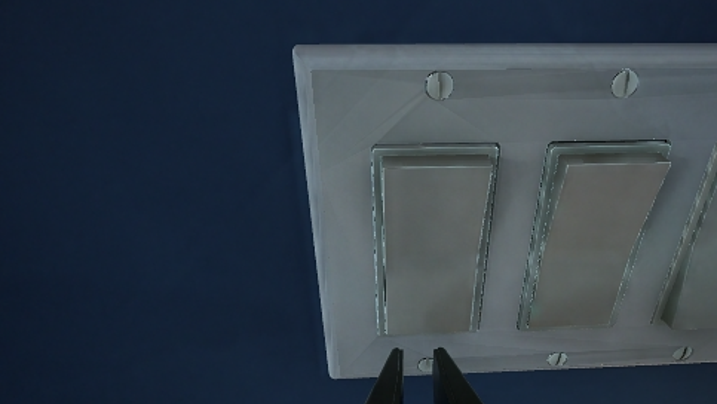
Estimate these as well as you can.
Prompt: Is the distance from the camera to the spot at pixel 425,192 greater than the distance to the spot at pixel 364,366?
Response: No

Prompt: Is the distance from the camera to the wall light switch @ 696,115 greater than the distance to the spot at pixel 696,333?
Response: No

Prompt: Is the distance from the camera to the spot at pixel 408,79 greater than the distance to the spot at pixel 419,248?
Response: No

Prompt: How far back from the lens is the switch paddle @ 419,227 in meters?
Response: 0.109

